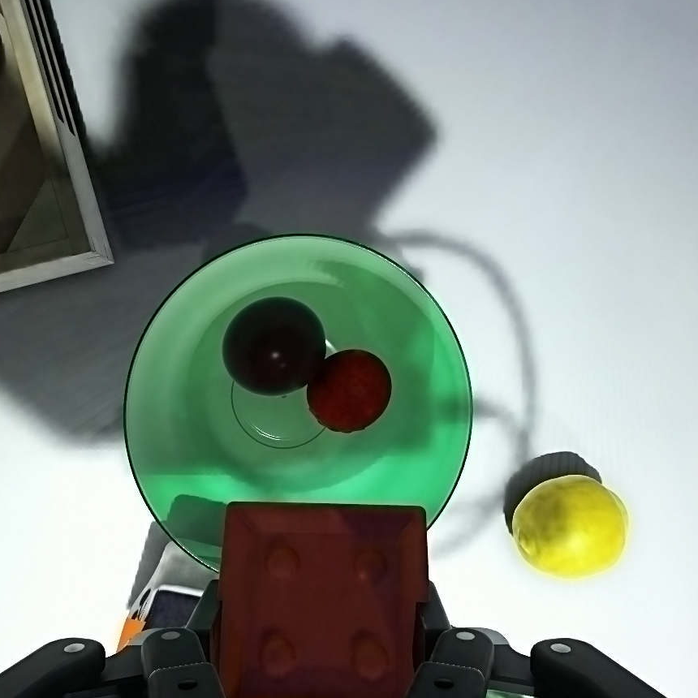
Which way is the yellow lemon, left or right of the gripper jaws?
Right

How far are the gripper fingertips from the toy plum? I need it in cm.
About 14.3 cm

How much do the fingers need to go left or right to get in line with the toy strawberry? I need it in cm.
Right: 1.7 cm

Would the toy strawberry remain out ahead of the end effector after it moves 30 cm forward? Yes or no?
No

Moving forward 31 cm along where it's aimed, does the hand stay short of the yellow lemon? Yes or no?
No

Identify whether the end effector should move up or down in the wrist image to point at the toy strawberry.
Up

